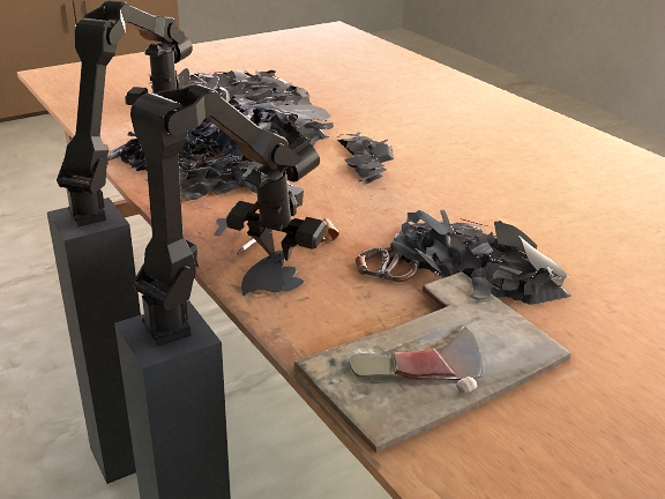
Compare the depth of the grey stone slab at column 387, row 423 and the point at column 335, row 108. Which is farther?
The point at column 335, row 108, by depth.

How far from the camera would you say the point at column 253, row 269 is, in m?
Around 1.47 m.

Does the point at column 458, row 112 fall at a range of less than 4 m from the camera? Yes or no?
Yes

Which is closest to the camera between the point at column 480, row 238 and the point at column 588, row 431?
Closer: the point at column 588, row 431

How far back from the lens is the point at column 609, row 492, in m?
Somewhere near 1.06 m.

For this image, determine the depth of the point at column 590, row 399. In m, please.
Estimated at 1.21 m.

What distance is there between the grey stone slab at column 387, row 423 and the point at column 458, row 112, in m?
approx 1.29 m

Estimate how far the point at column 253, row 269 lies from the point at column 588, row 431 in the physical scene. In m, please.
About 0.65 m.

